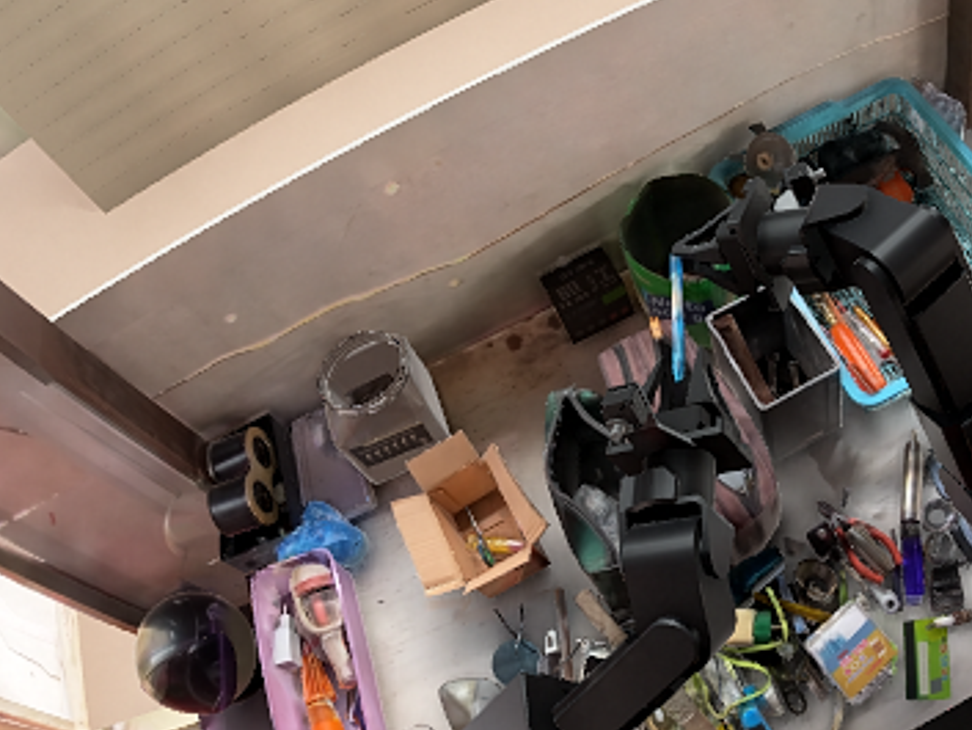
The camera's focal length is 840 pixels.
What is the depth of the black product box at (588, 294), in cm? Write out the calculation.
Real size ~ 10.0 cm
Edge pixels: (572, 261), (605, 327)
Size in pixels = sqrt((605 - 572)**2 + (327 - 261)**2) = 74 px
Distance = focal length * real size / size in pixels = 840 * 10.0 / 74 = 113.5 cm
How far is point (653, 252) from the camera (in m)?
1.129
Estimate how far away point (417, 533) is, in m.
0.957
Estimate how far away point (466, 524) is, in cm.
105.0
